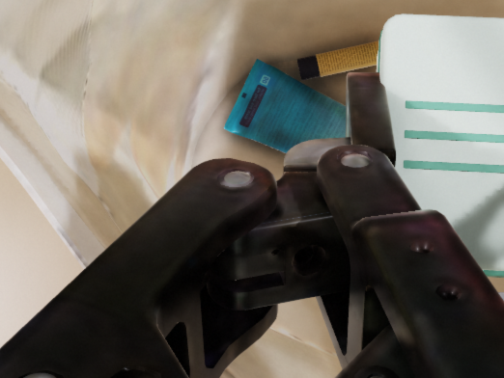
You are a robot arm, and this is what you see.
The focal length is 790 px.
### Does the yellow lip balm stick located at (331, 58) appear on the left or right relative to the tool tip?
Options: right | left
left

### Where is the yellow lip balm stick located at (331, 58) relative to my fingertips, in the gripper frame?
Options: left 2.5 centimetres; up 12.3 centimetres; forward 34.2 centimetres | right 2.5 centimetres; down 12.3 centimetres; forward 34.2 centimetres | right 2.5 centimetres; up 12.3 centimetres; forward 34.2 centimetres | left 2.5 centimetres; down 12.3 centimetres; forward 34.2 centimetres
left 2.5 centimetres; down 12.3 centimetres; forward 34.2 centimetres

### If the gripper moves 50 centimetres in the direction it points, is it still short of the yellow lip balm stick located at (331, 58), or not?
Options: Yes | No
No

